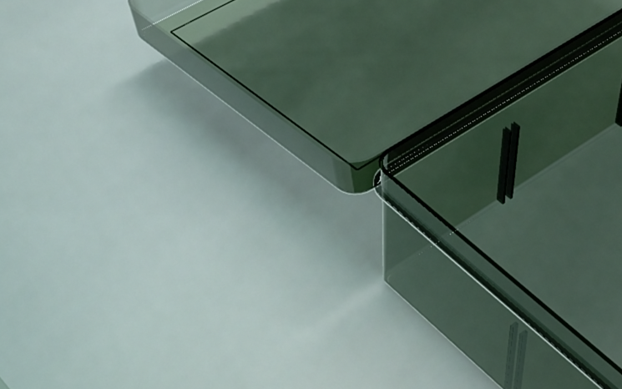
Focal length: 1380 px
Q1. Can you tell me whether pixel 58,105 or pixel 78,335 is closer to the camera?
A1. Pixel 78,335.

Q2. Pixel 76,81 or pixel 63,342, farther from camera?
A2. Pixel 76,81.

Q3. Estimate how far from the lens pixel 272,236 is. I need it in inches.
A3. 16.2 inches.

